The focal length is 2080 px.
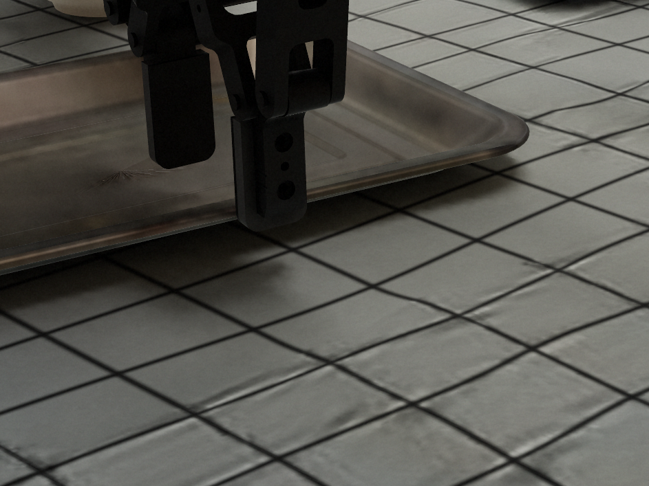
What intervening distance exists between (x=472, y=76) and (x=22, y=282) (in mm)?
253

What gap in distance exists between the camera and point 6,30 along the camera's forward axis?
926 millimetres

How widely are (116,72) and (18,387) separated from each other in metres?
0.256

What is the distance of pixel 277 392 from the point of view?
583 millimetres

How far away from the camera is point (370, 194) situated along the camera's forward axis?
2.378 ft

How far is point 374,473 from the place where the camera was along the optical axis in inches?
21.21

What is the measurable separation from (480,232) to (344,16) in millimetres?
113

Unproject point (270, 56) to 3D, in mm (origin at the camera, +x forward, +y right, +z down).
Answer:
(605, -16, -54)

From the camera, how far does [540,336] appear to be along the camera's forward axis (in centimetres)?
61.2

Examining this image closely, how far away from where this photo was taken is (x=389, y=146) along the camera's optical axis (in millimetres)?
765

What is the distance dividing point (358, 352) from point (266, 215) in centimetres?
6.6

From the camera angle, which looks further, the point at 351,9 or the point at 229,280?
the point at 351,9

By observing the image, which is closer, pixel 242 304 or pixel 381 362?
pixel 381 362

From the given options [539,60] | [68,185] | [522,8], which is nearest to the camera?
[68,185]

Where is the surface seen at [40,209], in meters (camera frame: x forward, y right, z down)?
(0.716, -0.098, -0.012)

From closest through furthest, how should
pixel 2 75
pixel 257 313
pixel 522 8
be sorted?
pixel 257 313 < pixel 2 75 < pixel 522 8

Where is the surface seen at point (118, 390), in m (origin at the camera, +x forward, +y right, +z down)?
(0.589, -0.058, 0.042)

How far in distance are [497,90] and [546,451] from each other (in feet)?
0.999

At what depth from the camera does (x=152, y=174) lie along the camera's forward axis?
2.441 feet

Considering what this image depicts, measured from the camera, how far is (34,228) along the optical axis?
0.698 m

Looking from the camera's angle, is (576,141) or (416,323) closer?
(416,323)

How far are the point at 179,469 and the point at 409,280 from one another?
0.135 m

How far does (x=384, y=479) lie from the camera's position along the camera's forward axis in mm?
536
